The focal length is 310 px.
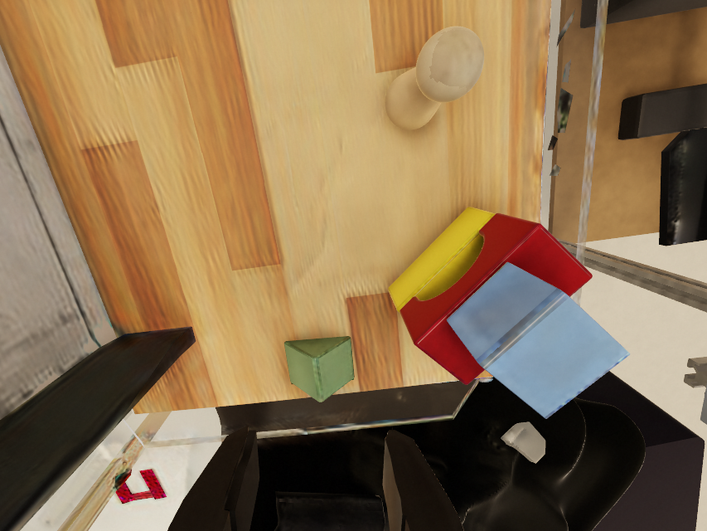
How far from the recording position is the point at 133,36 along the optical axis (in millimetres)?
132

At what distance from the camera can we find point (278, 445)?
1.117 ft

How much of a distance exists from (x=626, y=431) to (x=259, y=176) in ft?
1.086

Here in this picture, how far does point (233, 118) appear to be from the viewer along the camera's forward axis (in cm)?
14.5

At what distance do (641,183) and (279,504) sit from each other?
68.6 centimetres

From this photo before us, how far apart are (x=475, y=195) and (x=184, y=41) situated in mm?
157

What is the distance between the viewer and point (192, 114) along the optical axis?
14.3 centimetres

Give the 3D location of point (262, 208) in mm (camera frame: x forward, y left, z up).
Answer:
(158, 49, 30)

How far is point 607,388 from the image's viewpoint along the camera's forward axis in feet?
1.154

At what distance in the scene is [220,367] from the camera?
18.5 cm

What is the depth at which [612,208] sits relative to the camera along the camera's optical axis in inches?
21.74

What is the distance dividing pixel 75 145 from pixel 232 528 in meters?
0.181

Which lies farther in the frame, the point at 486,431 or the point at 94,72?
the point at 486,431

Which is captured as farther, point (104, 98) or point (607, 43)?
point (607, 43)

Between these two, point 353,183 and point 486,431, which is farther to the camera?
point 486,431

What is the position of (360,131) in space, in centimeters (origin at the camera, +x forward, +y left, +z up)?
(15.1, -0.3, 6.5)

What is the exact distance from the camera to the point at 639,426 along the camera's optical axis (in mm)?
306

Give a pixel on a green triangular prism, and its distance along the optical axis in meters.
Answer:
[308, 363], 0.168 meters

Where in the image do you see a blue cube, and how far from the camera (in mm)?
[535, 340], 87 mm
